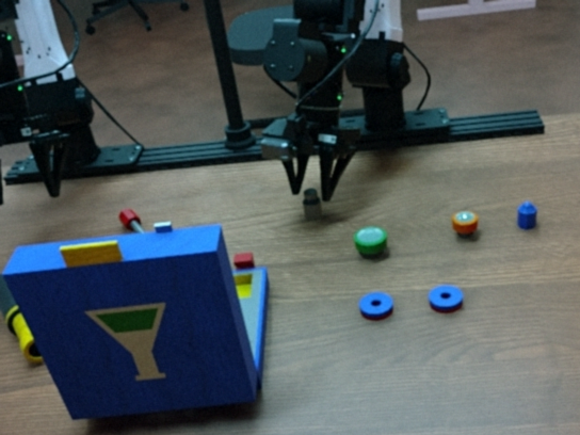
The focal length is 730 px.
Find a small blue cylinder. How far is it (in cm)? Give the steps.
Location: (530, 218)
Edge pixels: (527, 201), (527, 230)
Apparent span = 230 - 201 = 29 px
Physical span ≈ 3.7 cm
Depth = focal length × physical span / apparent span = 730 × 3.7 / 29 = 93.1 cm
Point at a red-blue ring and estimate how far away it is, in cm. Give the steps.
Location: (371, 306)
Edge pixels: (359, 306), (393, 306)
Apparent span = 393 - 359 = 34 px
Physical span ≈ 3.8 cm
Depth = focal length × physical span / apparent span = 730 × 3.8 / 34 = 81.6 cm
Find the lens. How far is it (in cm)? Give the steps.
Location: (369, 247)
Edge pixels: (355, 243), (387, 243)
Apparent span = 387 - 355 = 32 px
Physical span ≈ 3.9 cm
Depth = focal length × physical span / apparent span = 730 × 3.9 / 32 = 89.0 cm
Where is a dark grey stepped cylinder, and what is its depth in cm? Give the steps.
Location: (317, 212)
Edge pixels: (309, 187), (314, 220)
Apparent span = √((314 - 309)² + (220 - 187)²) = 33 px
Physical span ≈ 4.5 cm
Depth = focal length × physical span / apparent span = 730 × 4.5 / 33 = 99.5 cm
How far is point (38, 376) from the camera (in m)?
0.81
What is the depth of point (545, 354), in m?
0.75
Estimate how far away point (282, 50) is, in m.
0.87
